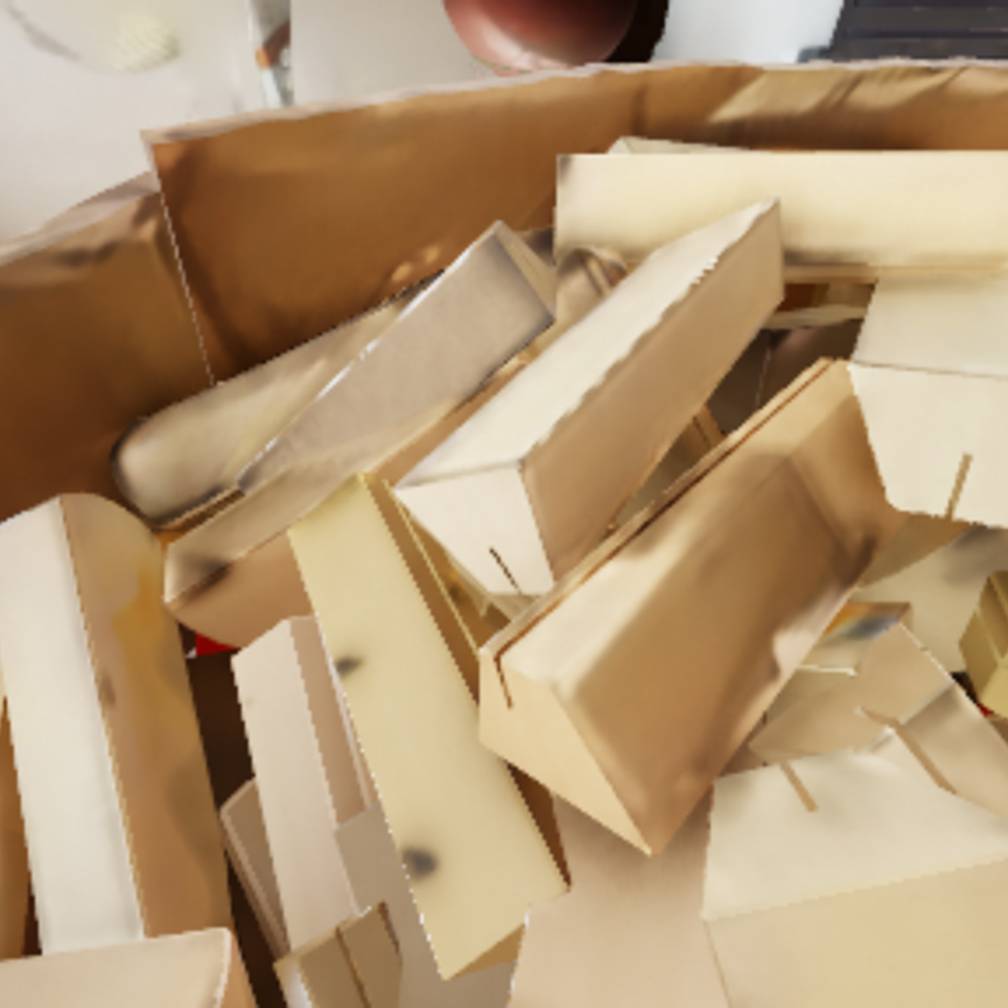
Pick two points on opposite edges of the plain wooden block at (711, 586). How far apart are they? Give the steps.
Real size ≈ 3.1 cm
Edges: (626, 524), (804, 654)
Apparent size = √((804 − 626)² + (654 − 524)²) = 220 px
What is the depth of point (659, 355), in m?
0.106
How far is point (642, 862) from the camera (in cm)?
8.6
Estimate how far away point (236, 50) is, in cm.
125.6
